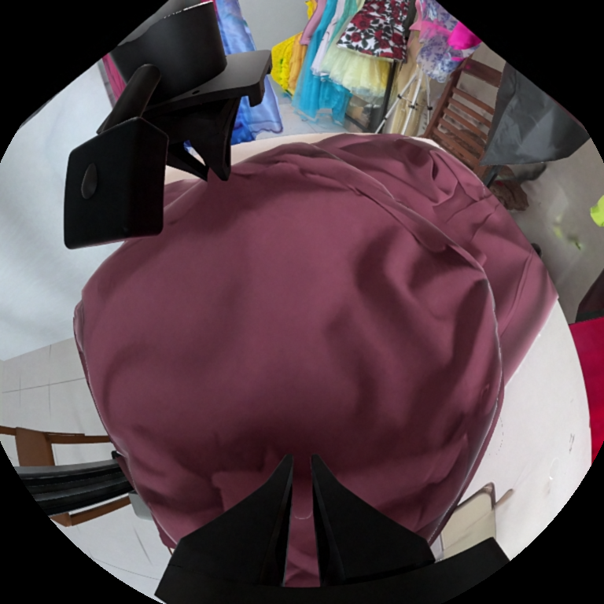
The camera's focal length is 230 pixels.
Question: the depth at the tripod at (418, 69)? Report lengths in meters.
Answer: Roughly 0.684 m from the viewpoint.

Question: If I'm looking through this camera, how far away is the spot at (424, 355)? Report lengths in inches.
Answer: Roughly 4.7 in from the viewpoint.

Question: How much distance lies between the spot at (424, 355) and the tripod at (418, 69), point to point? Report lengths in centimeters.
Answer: Looks like 156.7 cm.

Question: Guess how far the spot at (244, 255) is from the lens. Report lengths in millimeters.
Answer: It's roughly 150 mm from the lens.

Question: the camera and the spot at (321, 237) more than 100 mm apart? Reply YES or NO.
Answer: YES

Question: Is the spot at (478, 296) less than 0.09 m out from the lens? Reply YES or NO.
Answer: NO

